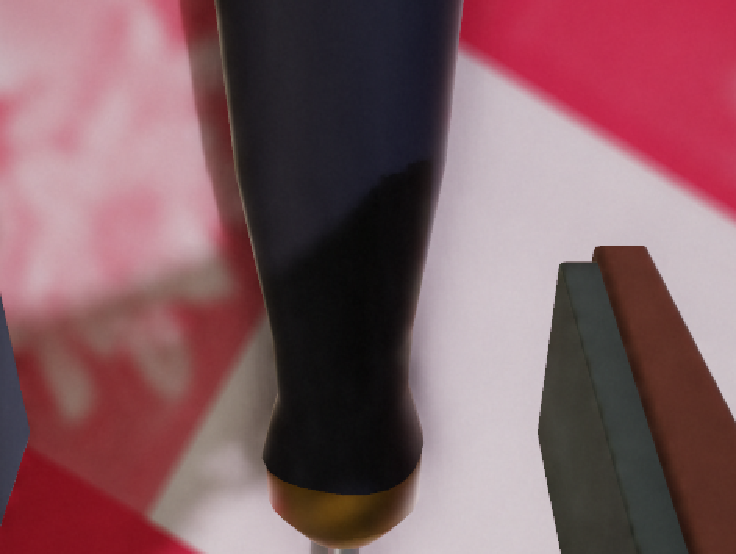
Question: What's the camera depth reading for the surface at <627, 412>? Use inches. Format: JSON
Answer: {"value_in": 3.1}

Question: Which is farther out, the surface at <660, 249> or the surface at <397, 96>? Format: JSON
Answer: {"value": "surface at <660, 249>"}

Question: I'm trying to figure out if the surface at <249, 252> or the surface at <361, 218> is closer to the camera. Which? Format: JSON
Answer: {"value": "surface at <361, 218>"}

Question: Estimate how far the surface at <660, 249> lies from the surface at <249, 252> in the physical scene. Use inches. Format: JSON
Answer: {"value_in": 2.3}

Question: What's the range from the camera to the surface at <153, 388>? Use inches. Format: JSON
Answer: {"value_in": 7.4}

